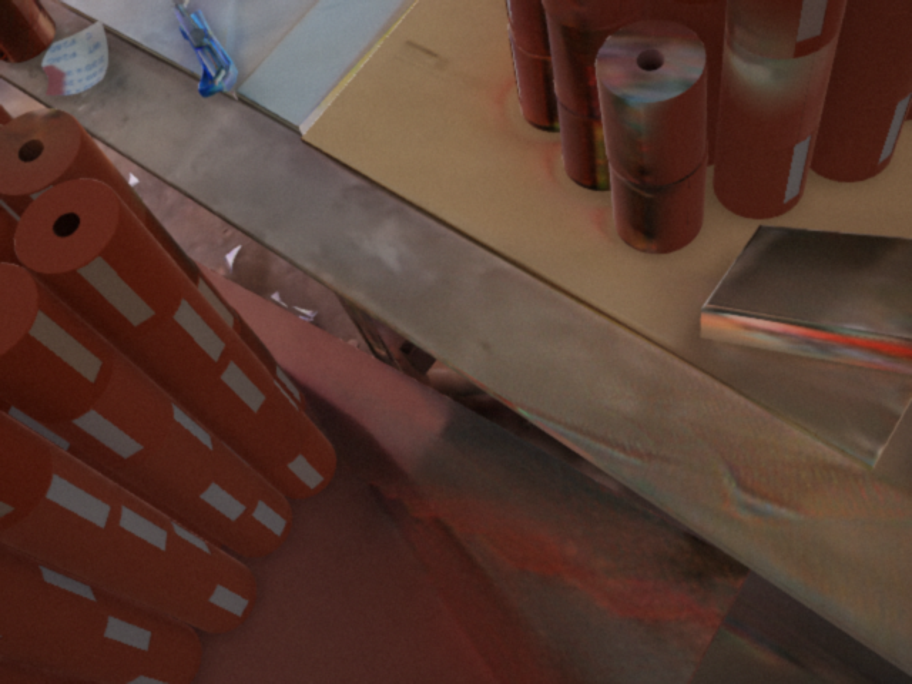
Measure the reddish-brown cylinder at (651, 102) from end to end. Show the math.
Real size ~ 12.3 cm
Endpoints: (651, 19), (651, 184)
Size in pixels = 184 - 19 = 165 px
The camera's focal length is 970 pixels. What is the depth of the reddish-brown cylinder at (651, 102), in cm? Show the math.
Depth = focal length * real size / size in pixels = 970 * 12.3 / 165 = 72.3 cm
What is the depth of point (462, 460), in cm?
107.0
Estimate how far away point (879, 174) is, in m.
0.84
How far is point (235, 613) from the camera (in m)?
1.01
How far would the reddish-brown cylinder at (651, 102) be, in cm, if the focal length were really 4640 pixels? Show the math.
Depth = focal length * real size / size in pixels = 4640 * 12.3 / 165 = 345.9 cm
